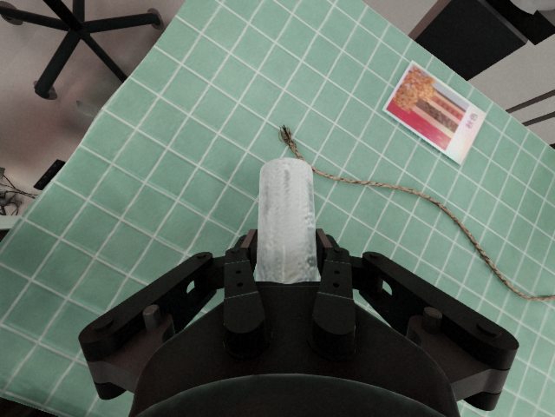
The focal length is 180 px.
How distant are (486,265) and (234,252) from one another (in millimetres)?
371

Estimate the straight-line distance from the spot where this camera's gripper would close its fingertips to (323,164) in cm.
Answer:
13.2

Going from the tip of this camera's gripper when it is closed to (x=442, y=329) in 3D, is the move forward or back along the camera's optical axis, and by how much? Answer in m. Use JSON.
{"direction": "back", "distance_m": 0.087}

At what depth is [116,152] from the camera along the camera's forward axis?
20.4 centimetres

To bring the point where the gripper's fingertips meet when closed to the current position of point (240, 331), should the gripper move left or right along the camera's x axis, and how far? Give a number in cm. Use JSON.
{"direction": "left", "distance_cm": 1.7}

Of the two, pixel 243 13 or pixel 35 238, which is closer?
pixel 35 238

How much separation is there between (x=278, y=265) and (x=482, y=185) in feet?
1.139

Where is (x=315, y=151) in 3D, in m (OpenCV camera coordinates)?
(0.049, -0.073, 0.237)

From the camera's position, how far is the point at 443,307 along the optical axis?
2.58 inches

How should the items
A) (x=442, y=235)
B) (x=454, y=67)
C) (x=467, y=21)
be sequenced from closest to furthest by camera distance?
(x=442, y=235) → (x=467, y=21) → (x=454, y=67)

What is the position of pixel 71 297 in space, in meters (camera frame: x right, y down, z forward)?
(-0.210, 0.091, 0.187)

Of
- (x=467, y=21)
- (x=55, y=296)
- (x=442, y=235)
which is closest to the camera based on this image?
(x=55, y=296)

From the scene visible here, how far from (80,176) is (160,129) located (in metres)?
0.097

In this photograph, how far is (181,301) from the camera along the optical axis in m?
0.085

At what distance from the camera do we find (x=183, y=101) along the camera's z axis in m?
0.217

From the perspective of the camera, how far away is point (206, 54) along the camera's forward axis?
0.733ft

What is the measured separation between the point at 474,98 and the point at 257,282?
413mm

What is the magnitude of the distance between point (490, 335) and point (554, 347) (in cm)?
45.3

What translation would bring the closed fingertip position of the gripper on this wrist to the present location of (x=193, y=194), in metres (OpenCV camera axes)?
(-0.103, -0.044, 0.061)

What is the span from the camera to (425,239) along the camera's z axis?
0.254 meters

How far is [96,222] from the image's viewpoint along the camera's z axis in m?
0.197

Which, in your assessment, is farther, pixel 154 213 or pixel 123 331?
pixel 154 213

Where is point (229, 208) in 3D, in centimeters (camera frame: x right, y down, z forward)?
(-5.7, 0.1, 21.6)

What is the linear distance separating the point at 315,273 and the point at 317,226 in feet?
0.357

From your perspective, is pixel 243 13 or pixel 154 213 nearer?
pixel 154 213

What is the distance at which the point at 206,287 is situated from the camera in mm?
104

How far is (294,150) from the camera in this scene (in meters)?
0.228
